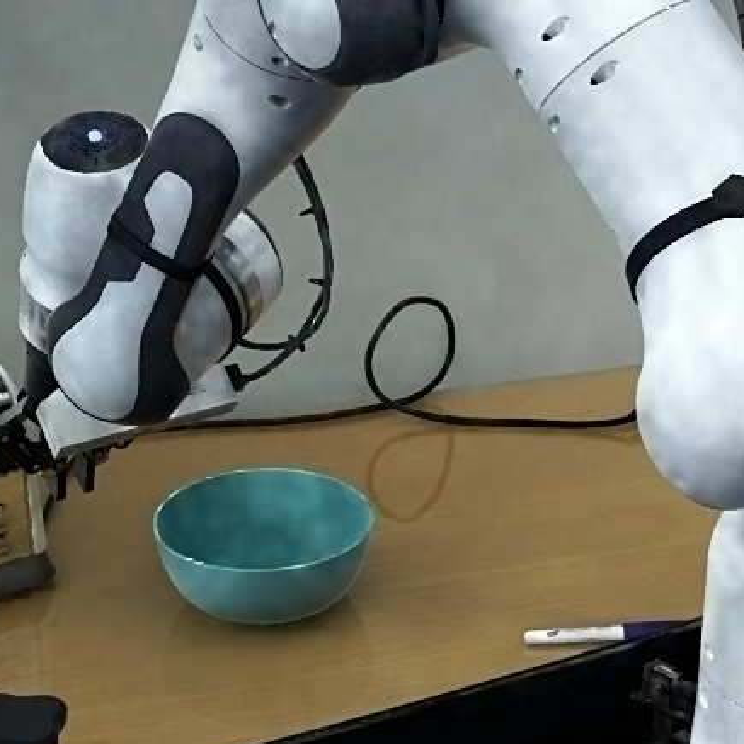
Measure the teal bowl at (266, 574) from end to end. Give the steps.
Physical span ≈ 16.2 cm
Endpoints: (157, 545), (369, 545)
Apparent span = 369 - 157 = 212 px
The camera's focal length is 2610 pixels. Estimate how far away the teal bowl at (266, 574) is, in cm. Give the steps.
Distance = focal length * physical span / apparent span = 2610 * 16.2 / 212 = 199.4 cm
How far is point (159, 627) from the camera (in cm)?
203.6
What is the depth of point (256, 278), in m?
1.747
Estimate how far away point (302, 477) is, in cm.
212.8
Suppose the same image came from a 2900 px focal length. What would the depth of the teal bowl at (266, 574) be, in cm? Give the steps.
Distance = focal length * physical span / apparent span = 2900 * 16.2 / 212 = 221.6 cm
